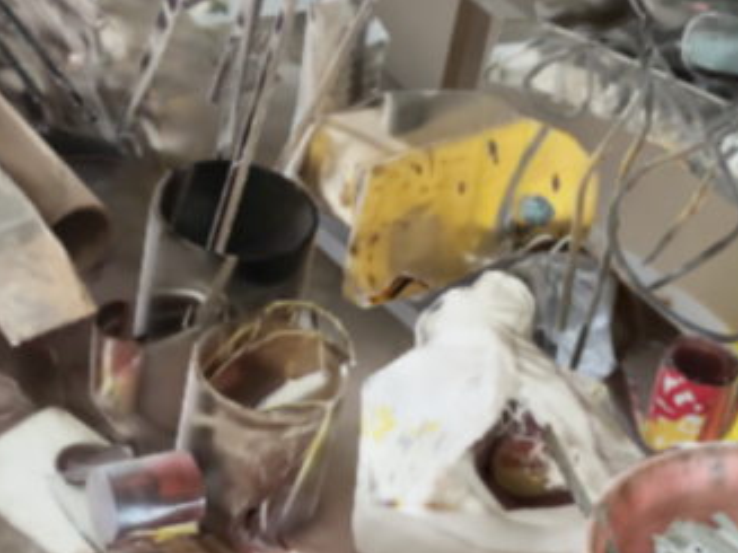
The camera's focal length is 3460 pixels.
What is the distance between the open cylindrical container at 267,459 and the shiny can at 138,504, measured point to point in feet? 0.6
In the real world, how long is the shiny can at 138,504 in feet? 0.5
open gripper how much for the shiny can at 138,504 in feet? 0.3
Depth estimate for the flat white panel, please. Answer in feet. 15.1
